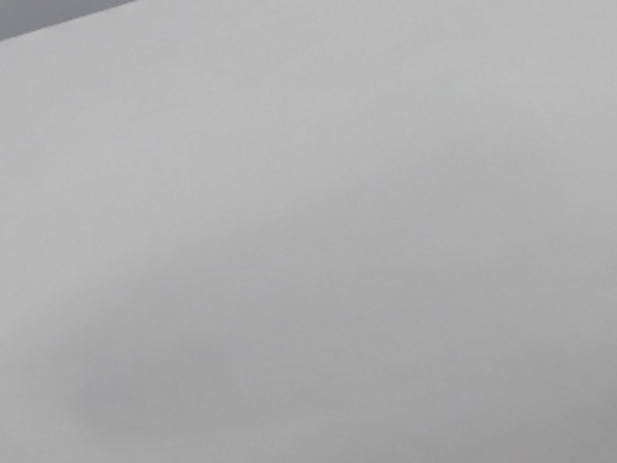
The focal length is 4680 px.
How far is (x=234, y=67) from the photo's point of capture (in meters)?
0.828

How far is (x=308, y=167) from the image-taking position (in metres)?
0.733

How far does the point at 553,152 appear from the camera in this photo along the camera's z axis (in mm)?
700

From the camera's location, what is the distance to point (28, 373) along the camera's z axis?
0.651 meters

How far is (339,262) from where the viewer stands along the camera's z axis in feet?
2.189

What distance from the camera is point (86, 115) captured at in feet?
2.691

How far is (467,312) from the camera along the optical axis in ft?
2.040

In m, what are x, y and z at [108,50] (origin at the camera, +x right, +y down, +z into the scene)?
(-0.037, -0.034, 0.876)

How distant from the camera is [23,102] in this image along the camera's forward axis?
847 millimetres

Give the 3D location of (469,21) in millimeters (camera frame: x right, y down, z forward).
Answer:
(28, -37, 814)

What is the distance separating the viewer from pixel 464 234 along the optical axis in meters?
0.664

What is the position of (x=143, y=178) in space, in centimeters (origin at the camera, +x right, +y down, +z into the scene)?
(-2.7, -0.9, 75.7)
